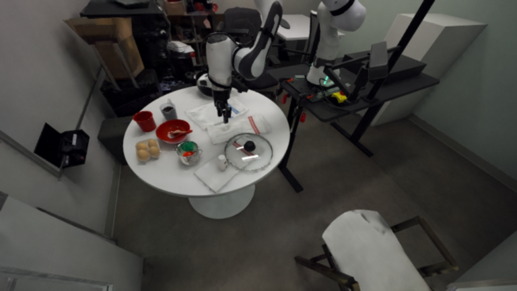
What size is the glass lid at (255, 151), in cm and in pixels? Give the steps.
Real size ≈ 24.4 cm
Endpoints: (224, 151), (273, 151)
Size in pixels = 273 - 224 = 49 px
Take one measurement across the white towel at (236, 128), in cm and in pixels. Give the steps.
Real size ≈ 35.0 cm
Endpoints: (209, 135), (267, 121)
Size in pixels = √((267 - 209)² + (135 - 121)²) = 60 px
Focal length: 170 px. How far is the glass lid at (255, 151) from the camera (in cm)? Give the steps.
Distance from the camera = focal length × real size / size in pixels = 170 × 24.4 / 49 = 84.7 cm
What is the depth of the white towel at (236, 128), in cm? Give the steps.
Distance from the camera = focal length × real size / size in pixels = 170 × 35.0 / 60 = 99.2 cm
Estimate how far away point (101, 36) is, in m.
1.221
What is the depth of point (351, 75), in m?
1.280
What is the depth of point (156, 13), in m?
1.653
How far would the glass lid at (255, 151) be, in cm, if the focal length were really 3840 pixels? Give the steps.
Distance from the camera = focal length × real size / size in pixels = 3840 × 24.4 / 49 = 1912.2 cm
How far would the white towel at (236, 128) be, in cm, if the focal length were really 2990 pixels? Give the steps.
Distance from the camera = focal length × real size / size in pixels = 2990 × 35.0 / 60 = 1744.2 cm
